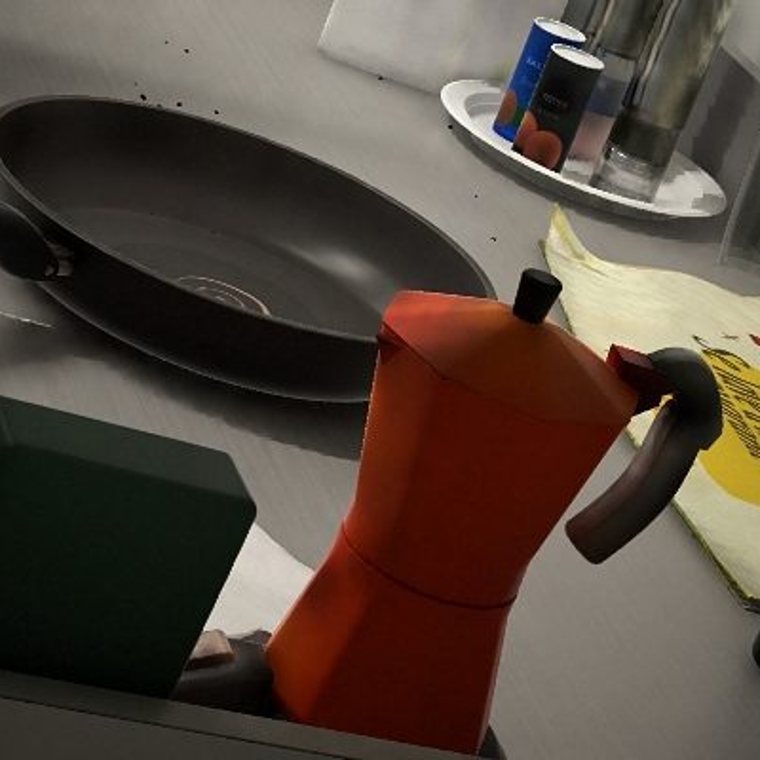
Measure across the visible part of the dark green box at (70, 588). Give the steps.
Physical span ≈ 9.4 cm
Edge pixels: (48, 678), (112, 423)
Apparent span = √((112 - 48)² + (678 - 423)²) = 263 px
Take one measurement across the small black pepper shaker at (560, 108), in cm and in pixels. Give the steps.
Physical span ≈ 4.0 cm
Edge pixels: (532, 97), (582, 117)
Apparent span = √((582 - 532)² + (117 - 97)²) = 54 px
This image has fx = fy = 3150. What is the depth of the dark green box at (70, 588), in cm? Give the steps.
Distance = focal length × physical span / apparent span = 3150 × 9.4 / 263 = 112.6 cm
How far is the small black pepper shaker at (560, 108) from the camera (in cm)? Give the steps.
Distance = focal length × physical span / apparent span = 3150 × 4.0 / 54 = 233.3 cm
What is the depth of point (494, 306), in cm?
125.5
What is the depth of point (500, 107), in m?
2.37
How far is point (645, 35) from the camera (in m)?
2.35
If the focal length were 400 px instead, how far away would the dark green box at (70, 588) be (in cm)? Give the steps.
Distance = focal length × physical span / apparent span = 400 × 9.4 / 263 = 14.3 cm
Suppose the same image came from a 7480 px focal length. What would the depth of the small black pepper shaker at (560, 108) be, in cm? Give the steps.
Distance = focal length × physical span / apparent span = 7480 × 4.0 / 54 = 554.1 cm
